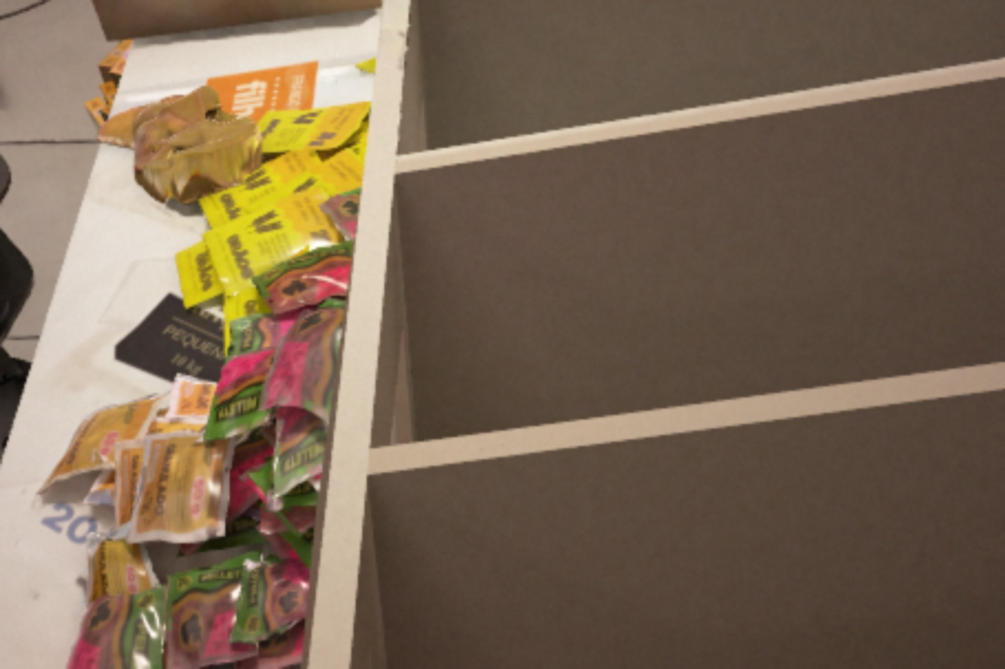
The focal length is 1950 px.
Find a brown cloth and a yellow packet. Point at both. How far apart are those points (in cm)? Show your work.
Brown cloth: pixel (204, 142), depth ≈ 160.7 cm
Yellow packet: pixel (257, 252), depth ≈ 150.1 cm
Gap across the image ≈ 10.5 cm
Depth gap = 160.7 − 150.1 = 10.6 cm
Distance = √(gap across the image² + depth gap²) = √(10.5² + 10.6²) = 14.9 cm
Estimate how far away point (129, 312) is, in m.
1.510
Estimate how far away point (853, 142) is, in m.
0.920
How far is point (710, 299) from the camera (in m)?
0.981
